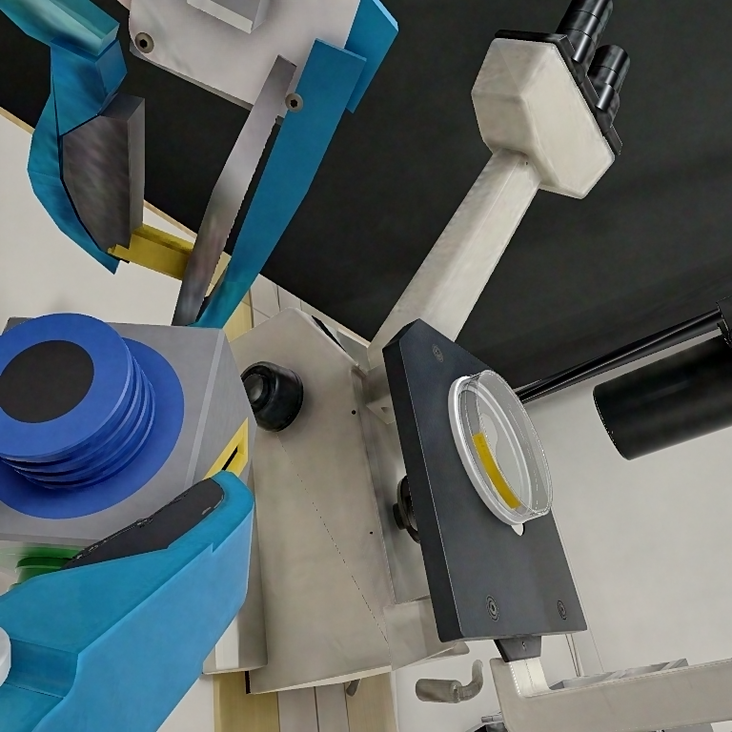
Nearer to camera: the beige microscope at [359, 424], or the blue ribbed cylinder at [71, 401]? the blue ribbed cylinder
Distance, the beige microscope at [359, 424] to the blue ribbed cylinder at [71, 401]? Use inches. 10 in
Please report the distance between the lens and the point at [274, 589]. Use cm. 40 cm
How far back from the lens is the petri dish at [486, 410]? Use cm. 36 cm
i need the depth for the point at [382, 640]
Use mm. 349 mm
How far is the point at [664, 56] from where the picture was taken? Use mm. 576 mm
